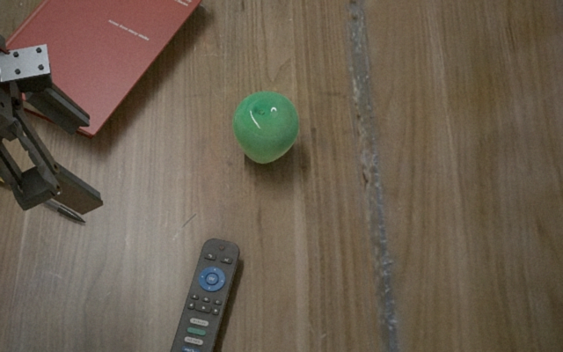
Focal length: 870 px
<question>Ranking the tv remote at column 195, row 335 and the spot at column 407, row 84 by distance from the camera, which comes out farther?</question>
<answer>The spot at column 407, row 84, it's more distant.</answer>
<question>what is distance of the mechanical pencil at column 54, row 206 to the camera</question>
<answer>Its depth is about 35.7in.</answer>
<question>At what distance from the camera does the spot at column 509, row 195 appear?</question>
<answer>It's about 36.8in away.</answer>
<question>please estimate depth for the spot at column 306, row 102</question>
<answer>That's 38.9in.</answer>
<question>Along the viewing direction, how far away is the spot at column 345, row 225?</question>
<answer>35.9in from the camera.</answer>
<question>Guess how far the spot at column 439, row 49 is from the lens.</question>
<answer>Maybe 40.6in.</answer>
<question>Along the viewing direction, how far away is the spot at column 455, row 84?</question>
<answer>That's 39.6in.</answer>
